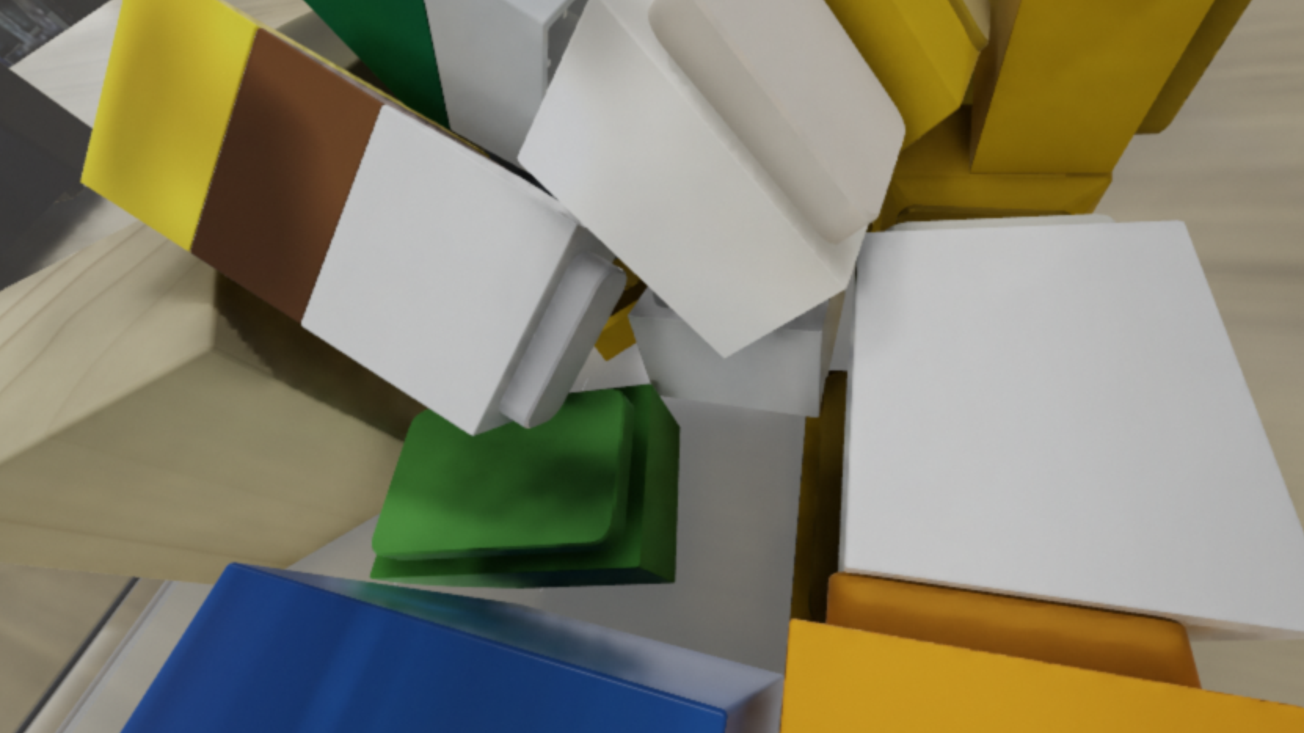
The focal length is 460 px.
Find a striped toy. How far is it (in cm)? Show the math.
Position in the image: (383, 211)
Edge pixels: (110, 56), (585, 363)
Size in the image = sqrt((585 - 110)^2 + (363 - 56)^2) = 566 px
Real size ≈ 7.4 cm
Distance from the camera = focal length * real size / size in the image = 460 * 7.4 / 566 = 6.0 cm
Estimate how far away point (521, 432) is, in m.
0.080
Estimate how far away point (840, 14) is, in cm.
5.5
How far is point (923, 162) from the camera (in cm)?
7.9
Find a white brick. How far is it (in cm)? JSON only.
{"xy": [1089, 394], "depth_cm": 4.1}
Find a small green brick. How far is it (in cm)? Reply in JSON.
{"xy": [598, 523], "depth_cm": 6.9}
